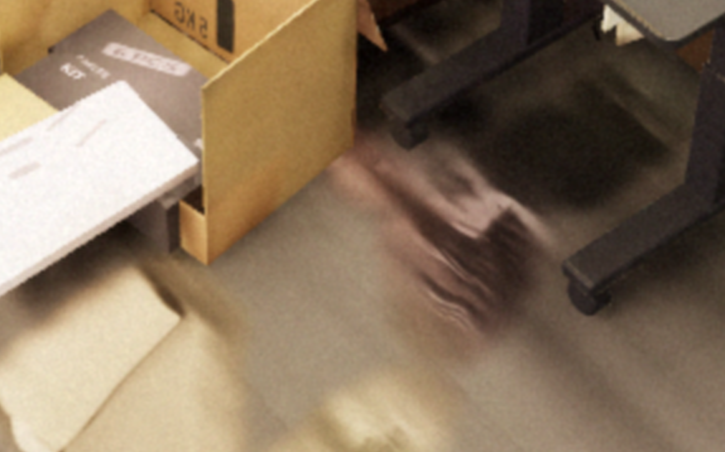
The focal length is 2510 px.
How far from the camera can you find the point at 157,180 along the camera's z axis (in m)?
3.804

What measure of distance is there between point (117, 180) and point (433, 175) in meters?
0.530

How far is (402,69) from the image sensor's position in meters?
4.167

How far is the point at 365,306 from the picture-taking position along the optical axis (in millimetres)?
3841

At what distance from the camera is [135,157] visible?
3.833 metres

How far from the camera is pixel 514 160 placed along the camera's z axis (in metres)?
4.040

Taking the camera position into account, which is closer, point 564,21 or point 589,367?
point 589,367

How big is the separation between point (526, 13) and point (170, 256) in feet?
2.249

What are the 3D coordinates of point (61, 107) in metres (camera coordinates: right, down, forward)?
(-0.474, -0.187, 3.945)

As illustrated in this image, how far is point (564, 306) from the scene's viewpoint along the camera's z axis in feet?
12.626

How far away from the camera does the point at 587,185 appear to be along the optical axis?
4008mm

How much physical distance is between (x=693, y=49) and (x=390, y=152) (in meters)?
0.535

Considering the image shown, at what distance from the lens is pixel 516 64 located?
13.325 feet

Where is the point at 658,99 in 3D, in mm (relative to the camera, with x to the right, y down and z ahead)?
(483, -207, 4132)

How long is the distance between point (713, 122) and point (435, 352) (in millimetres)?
536
